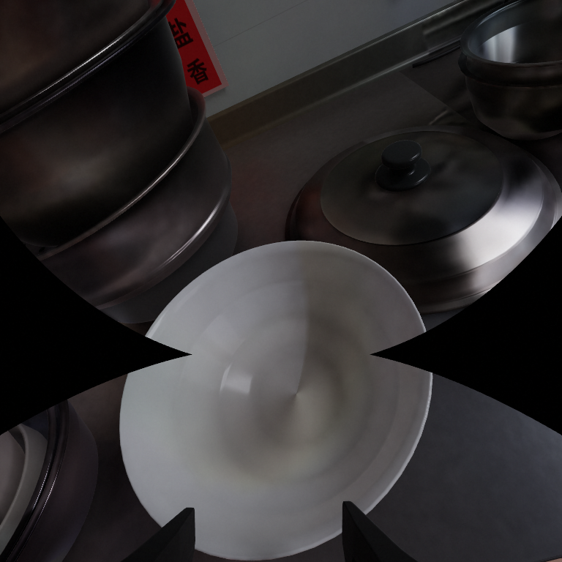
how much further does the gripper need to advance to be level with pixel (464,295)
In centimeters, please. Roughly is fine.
17

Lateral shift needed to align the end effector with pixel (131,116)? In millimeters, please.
99 to the left

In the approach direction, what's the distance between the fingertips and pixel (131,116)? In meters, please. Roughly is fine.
0.13

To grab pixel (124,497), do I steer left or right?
left

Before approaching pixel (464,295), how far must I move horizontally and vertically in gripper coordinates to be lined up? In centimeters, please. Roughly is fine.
16 to the right, then 6 up

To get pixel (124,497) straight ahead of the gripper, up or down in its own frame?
down

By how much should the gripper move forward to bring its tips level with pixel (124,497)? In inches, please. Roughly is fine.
6

